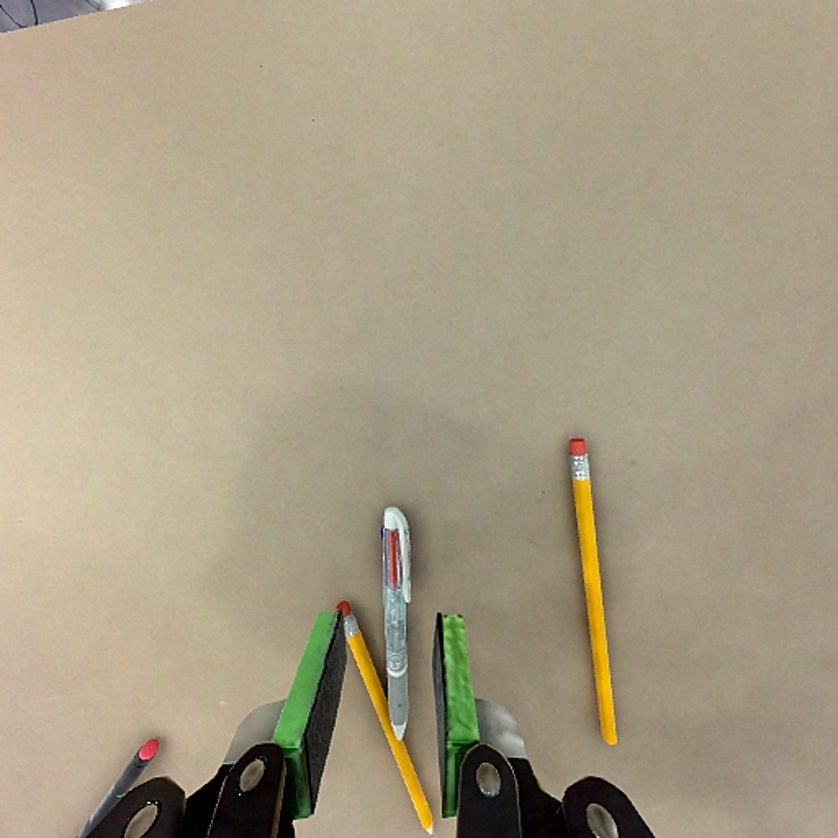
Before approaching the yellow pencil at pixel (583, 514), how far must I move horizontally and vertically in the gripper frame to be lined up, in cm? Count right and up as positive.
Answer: (8.9, 2.9)
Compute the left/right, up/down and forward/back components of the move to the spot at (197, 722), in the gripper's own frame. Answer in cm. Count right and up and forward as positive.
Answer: (-12.2, -11.1, 4.2)
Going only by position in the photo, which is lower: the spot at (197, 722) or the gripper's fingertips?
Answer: the spot at (197, 722)
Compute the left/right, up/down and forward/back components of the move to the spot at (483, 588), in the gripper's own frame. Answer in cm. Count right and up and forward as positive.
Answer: (4.5, -1.8, 4.2)
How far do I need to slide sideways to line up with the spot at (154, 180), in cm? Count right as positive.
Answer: -9.4
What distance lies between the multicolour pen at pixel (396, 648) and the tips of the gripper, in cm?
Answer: 5.4
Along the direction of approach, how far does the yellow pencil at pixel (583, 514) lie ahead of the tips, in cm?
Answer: 3.5
